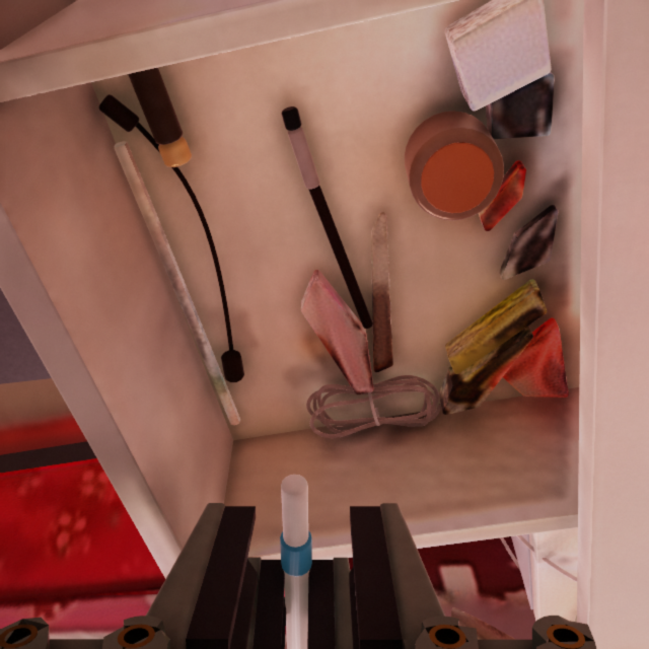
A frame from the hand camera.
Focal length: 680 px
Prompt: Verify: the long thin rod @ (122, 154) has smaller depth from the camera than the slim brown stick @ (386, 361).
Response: Yes

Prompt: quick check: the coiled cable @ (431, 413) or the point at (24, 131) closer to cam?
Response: The point at (24, 131)

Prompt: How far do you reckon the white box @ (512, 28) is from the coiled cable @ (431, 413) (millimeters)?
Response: 221 mm

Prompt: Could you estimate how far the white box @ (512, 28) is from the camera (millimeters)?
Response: 274 mm

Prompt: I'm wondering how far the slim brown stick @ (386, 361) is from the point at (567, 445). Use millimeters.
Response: 110 mm

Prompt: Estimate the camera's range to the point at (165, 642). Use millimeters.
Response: 111 mm

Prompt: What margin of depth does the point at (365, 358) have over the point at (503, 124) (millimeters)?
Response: 82 mm

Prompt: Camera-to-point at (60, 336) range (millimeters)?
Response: 252 mm

